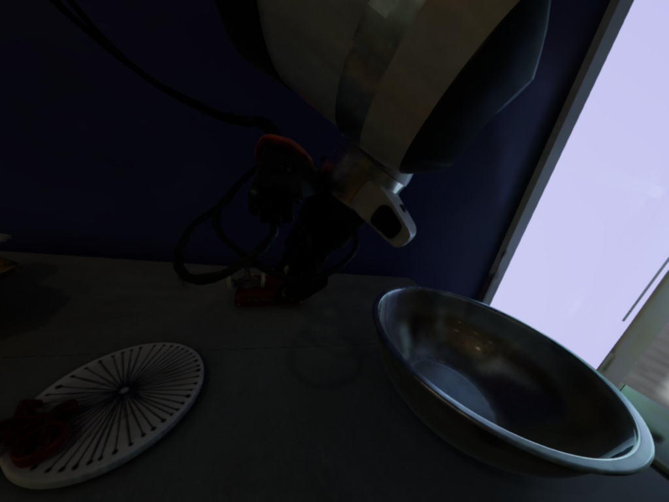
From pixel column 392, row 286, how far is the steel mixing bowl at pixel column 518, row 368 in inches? 9.8
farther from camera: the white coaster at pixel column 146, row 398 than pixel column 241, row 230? No.
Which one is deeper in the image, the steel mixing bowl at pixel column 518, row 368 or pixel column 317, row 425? steel mixing bowl at pixel column 518, row 368
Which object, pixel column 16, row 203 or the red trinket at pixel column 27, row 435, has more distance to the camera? pixel column 16, row 203
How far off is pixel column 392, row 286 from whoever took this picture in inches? 18.0
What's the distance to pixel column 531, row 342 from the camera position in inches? 8.8
